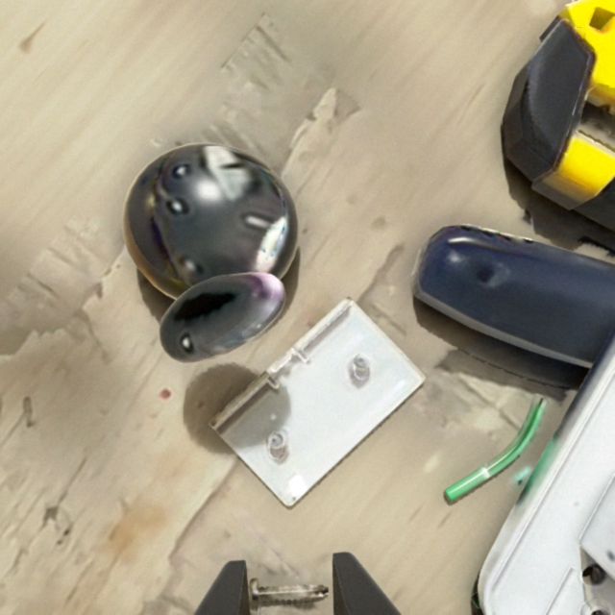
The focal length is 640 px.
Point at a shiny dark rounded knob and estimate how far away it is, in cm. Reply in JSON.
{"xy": [184, 203], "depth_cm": 12.6}
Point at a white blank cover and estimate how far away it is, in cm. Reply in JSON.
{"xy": [294, 436], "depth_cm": 14.4}
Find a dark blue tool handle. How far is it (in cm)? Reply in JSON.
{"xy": [527, 305], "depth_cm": 13.6}
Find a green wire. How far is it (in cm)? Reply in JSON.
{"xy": [537, 409], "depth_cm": 14.5}
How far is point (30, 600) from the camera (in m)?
0.141
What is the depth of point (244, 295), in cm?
10.8
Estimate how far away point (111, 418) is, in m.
0.145
